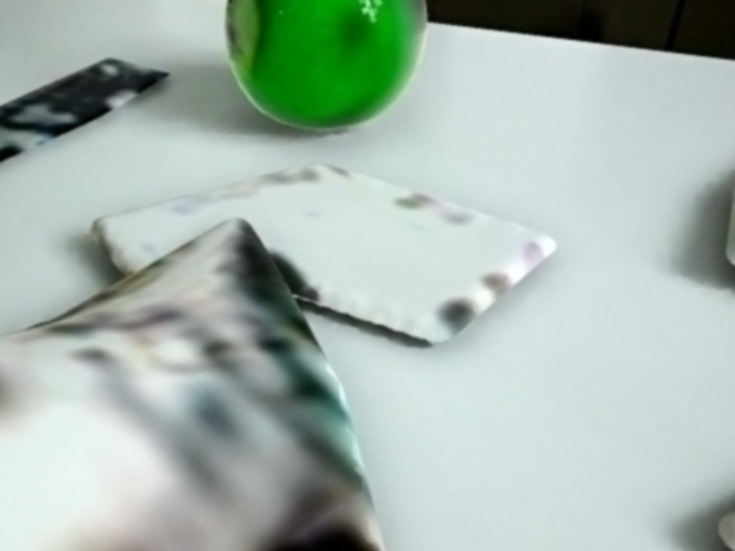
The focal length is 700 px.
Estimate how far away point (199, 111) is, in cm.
25.2
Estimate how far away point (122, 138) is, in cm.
23.6
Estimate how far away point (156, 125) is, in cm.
24.4
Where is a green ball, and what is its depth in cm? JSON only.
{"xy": [356, 2], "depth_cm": 19.6}
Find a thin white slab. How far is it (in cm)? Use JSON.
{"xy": [325, 254], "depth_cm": 16.7}
